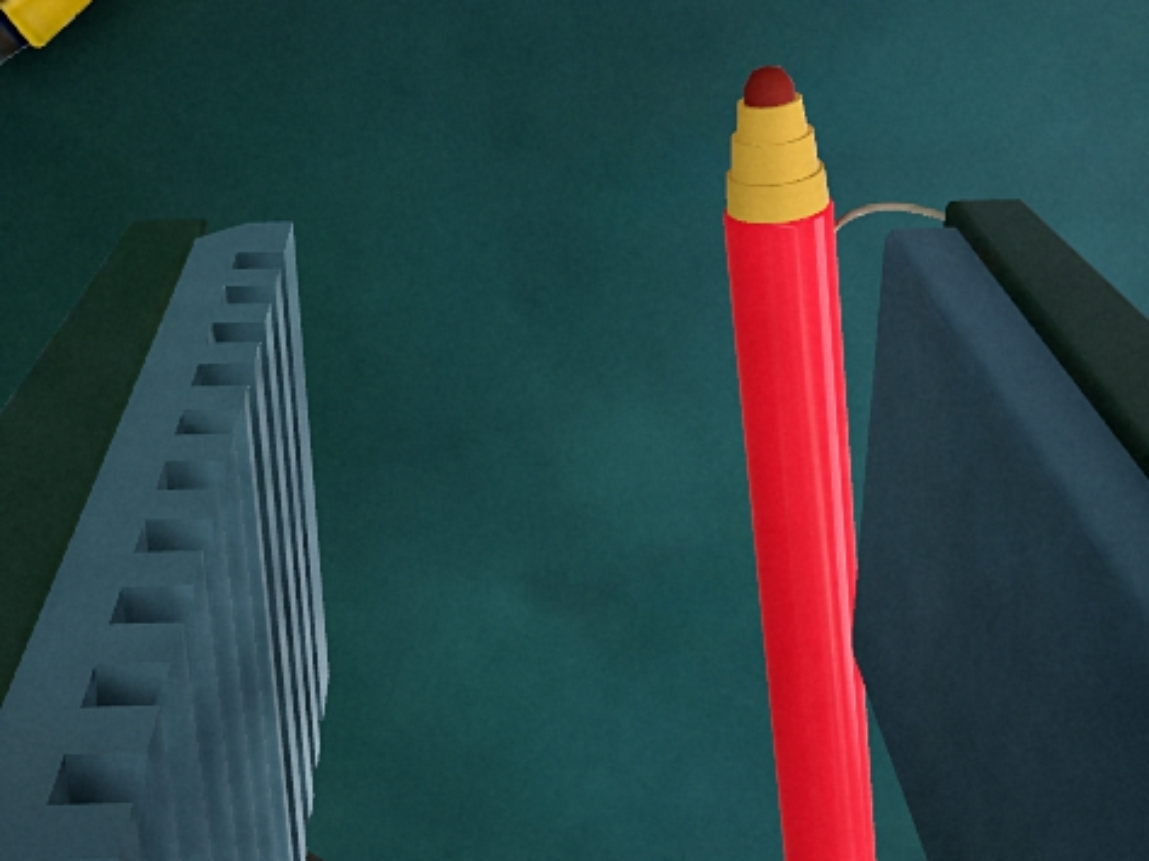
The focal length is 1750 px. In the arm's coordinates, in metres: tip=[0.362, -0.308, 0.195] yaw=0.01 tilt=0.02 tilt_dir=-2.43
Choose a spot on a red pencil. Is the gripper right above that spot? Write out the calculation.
Red pencil: at (796, 258)
Where the gripper would land: above the image
Offset right in the image ≈ 0.018 m
Offset up in the image ≈ -0.008 m
Image right, in the arm's axes = (cos(yaw), sin(yaw)) = (cos(0.01), sin(0.01)) = (1.000, 0.010)
Image up, in the arm's axes = (-sin(yaw), cos(yaw)) = (-0.010, 1.000)
Move = offset right × image right + offset up × image up = 0.018 × (1.000, 0.010) + (-0.008) × (-0.010, 1.000) = (0.018, -0.008) m
Target = tip + move = (0.362, -0.308) + (0.018, -0.008) = (0.380, -0.316) m
Distance to move = √(0.018² + (-0.008)²) = 0.01970 m
Lined up (within 0.02 m)? 0.01970 < 0.02, so yes
